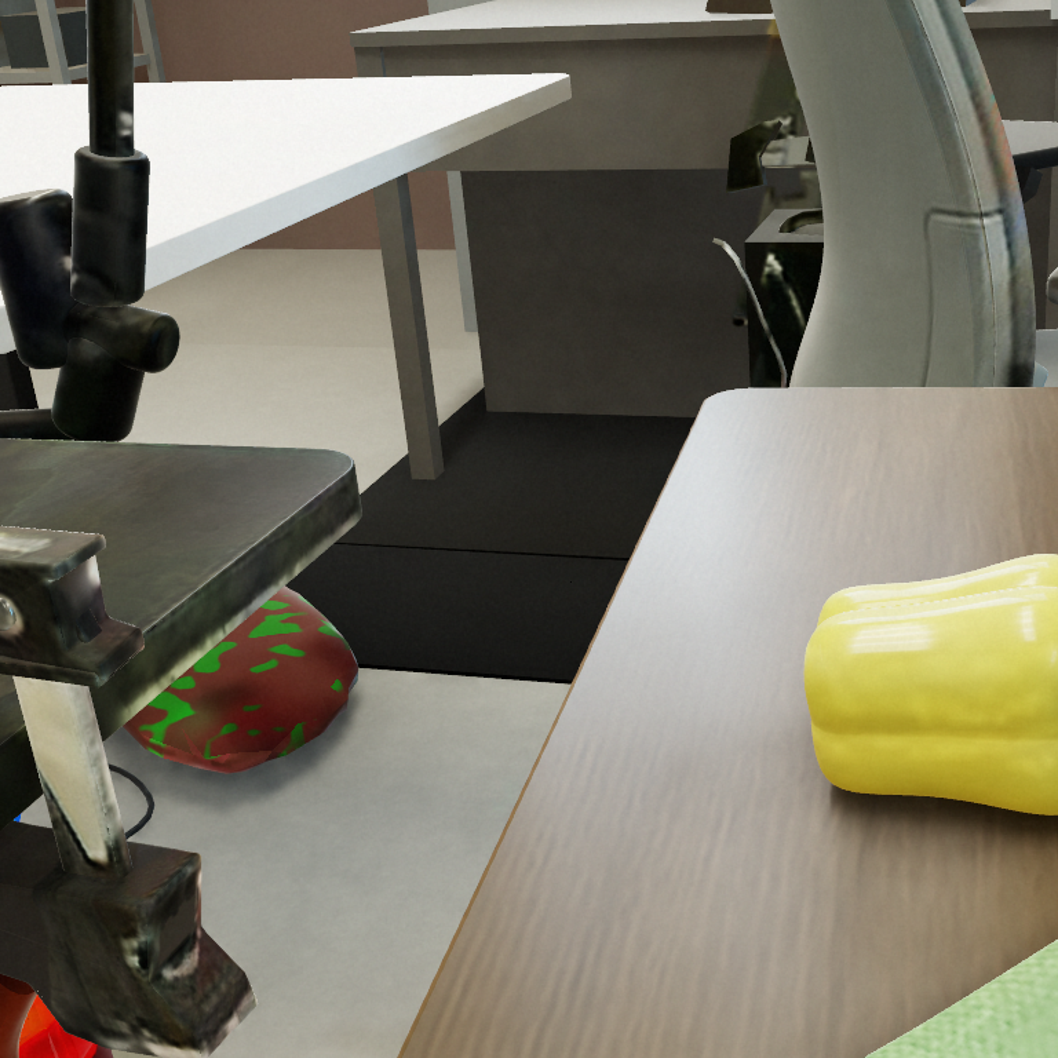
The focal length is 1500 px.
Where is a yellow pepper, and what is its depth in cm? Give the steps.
Pixel: (1011, 718)
Opposite edges: (980, 569), (1023, 812)
Size in pixels = √((1023 − 980)² + (812 − 569)²) = 247 px
True size ≈ 4.7 cm
Depth = focal length × true size ÷ size in pixels = 1500 × 4.7 ÷ 247 = 28.5 cm
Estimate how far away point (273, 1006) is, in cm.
128.8
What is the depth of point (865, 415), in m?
0.519
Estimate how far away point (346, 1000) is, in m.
1.290
